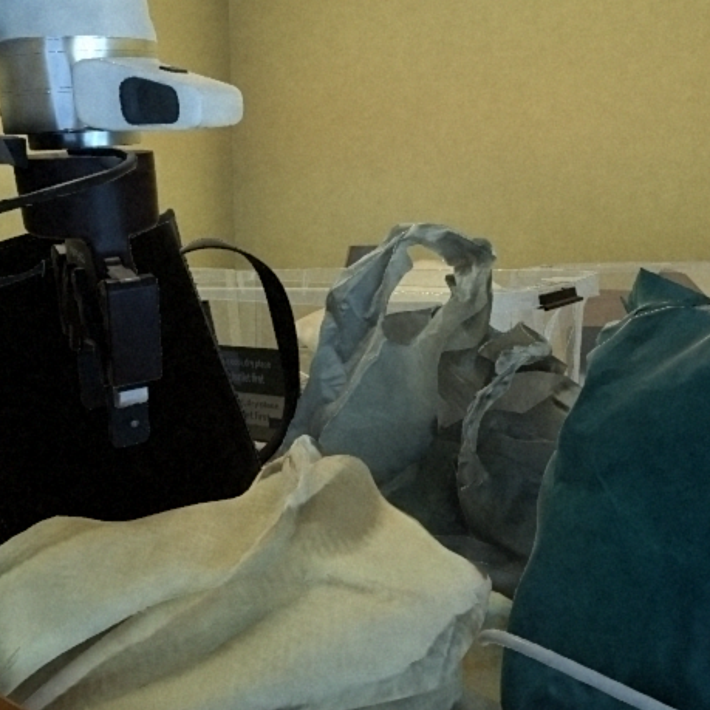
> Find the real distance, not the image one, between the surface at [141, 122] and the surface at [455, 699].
319 millimetres
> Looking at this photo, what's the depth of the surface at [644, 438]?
345 millimetres
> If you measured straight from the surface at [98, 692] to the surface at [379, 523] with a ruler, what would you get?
147 millimetres
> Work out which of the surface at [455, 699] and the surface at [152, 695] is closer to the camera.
The surface at [152, 695]
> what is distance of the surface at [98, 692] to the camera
330 millimetres
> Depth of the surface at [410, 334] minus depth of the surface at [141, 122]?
269 millimetres
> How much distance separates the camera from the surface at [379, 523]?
393 millimetres
